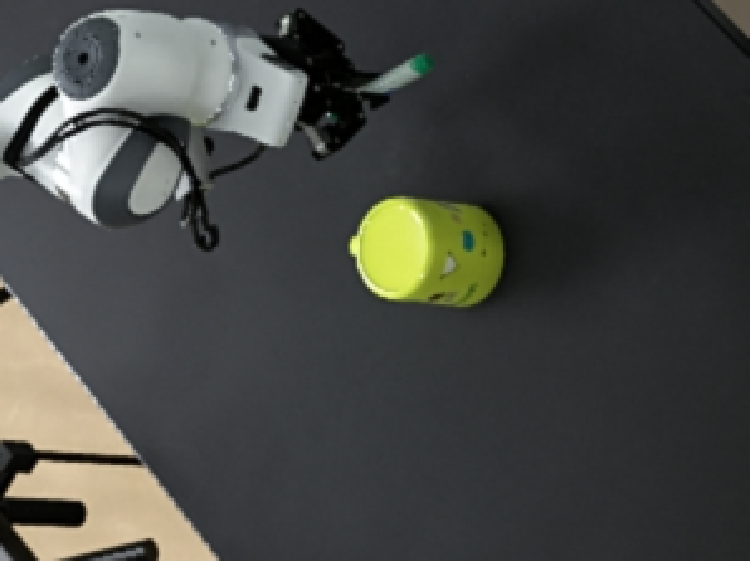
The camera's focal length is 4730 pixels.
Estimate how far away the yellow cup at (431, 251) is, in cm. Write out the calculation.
Actual size ≈ 12.9 cm
Edges: (349, 244), (502, 258)
Apparent size = sqrt((502 - 349)^2 + (258 - 244)^2) = 154 px
Distance from the camera = focal length * actual size / apparent size = 4730 * 12.9 / 154 = 396.2 cm
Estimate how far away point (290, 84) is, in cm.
385.0
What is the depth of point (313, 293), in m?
4.150
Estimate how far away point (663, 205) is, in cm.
388.9
